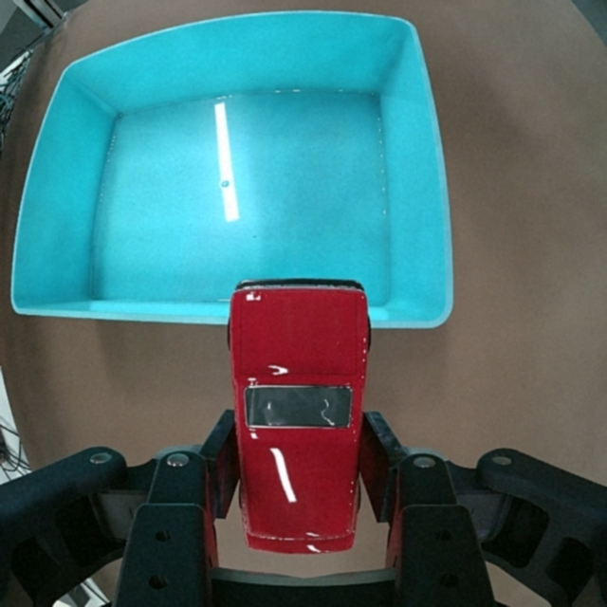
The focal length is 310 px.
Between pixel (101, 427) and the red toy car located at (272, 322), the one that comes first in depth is the red toy car located at (272, 322).
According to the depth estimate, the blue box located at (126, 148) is 0.26m from the camera.
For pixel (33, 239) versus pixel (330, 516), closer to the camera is pixel (330, 516).
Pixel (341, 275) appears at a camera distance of 0.26m.
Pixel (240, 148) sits 0.26m from the camera.
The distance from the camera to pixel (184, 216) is 0.26m.
